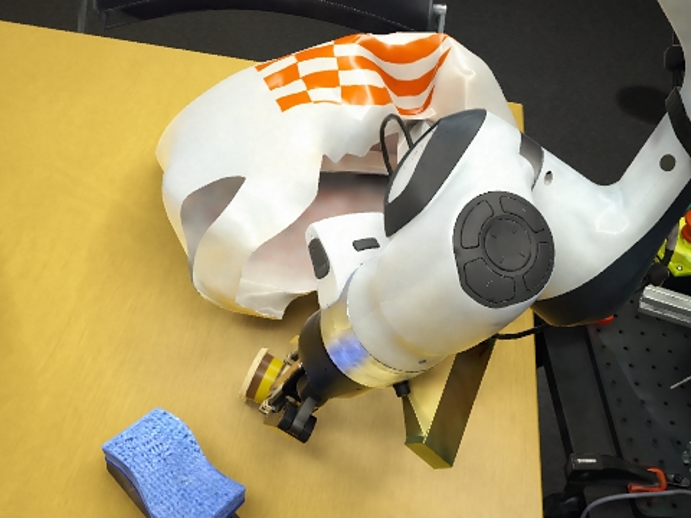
viewer distance to the point at (351, 400):
90.6 cm
the blue sponge at (172, 488) distance from lens:
75.4 cm
the point at (359, 314) depth (from camera):
66.0 cm
the point at (77, 115) distance from viewpoint:
116.6 cm
camera-to-point at (632, 409) distance:
103.8 cm
sensor-to-point at (179, 166) distance:
91.1 cm
nearer the camera, the point at (683, 393) or the point at (215, 481):
the point at (215, 481)
3D dist the point at (215, 481) to the point at (359, 314):
20.2 cm
